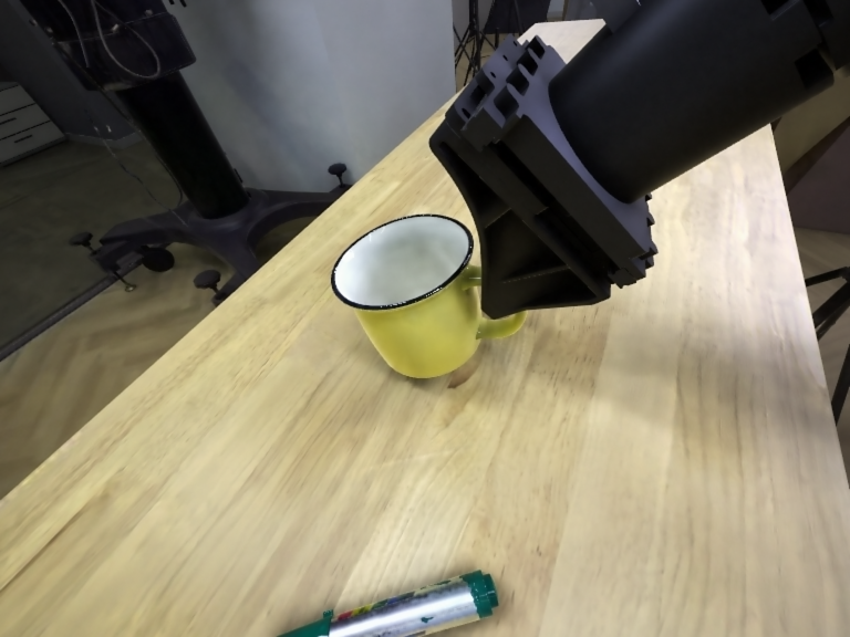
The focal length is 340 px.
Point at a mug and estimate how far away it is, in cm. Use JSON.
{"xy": [413, 269], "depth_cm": 27.8}
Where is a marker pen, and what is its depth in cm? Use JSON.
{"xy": [466, 596], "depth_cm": 17.1}
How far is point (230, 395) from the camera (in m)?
0.292
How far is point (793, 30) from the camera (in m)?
0.079
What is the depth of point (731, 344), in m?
0.263
